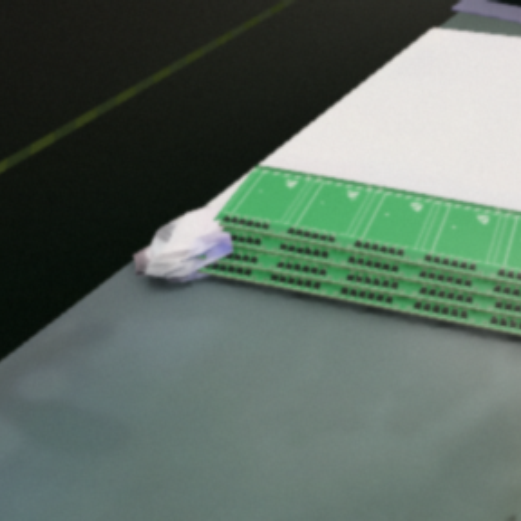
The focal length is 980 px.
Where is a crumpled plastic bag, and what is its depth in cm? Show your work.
Location: (181, 252)
Edge pixels: (135, 264), (229, 233)
Size in the image = sqrt((229 - 135)^2 + (264 - 233)^2) = 99 px
Physical size ≈ 5.6 cm
Distance from the camera = focal length * physical size / size in the image = 980 * 5.6 / 99 = 55.4 cm
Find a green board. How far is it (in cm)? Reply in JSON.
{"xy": [435, 310], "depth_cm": 50.3}
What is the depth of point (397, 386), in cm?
46.3
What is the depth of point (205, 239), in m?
0.549
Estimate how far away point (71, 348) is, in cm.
48.6
